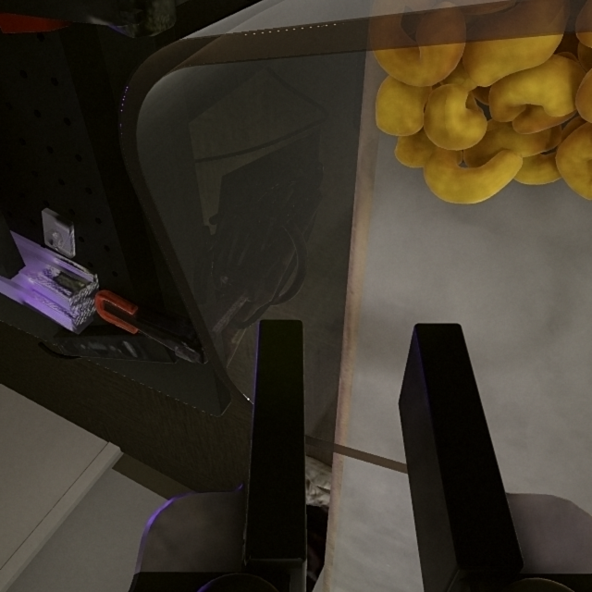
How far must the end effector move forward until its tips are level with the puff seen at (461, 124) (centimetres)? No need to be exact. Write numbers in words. twelve centimetres
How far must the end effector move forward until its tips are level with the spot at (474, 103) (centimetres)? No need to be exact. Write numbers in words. thirteen centimetres
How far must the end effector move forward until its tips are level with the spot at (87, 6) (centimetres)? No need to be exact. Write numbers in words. twenty-one centimetres
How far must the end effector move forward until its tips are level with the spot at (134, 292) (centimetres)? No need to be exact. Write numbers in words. twenty-five centimetres
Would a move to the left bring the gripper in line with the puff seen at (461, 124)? no
